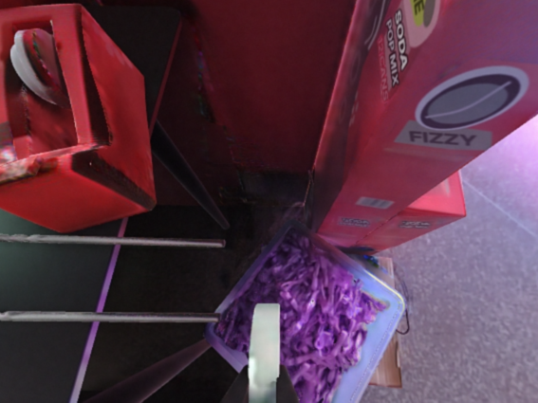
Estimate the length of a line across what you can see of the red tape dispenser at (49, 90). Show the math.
Real size ~ 15.1 cm
Edges: (41, 5), (64, 233)
Size in the image = sqrt((64 - 41)**2 + (233 - 5)**2) = 229 px
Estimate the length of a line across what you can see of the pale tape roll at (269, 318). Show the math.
Real size ~ 1.1 cm
Edges: (248, 353), (279, 353)
Size in the image = 279 - 248 = 31 px
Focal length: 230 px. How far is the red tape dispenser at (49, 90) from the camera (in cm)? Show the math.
Distance from the camera = focal length * real size / size in the image = 230 * 15.1 / 229 = 15.2 cm
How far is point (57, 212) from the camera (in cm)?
14.2
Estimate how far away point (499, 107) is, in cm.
15.7
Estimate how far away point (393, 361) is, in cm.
53.9
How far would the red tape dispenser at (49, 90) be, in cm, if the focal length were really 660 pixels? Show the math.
Distance from the camera = focal length * real size / size in the image = 660 * 15.1 / 229 = 43.5 cm
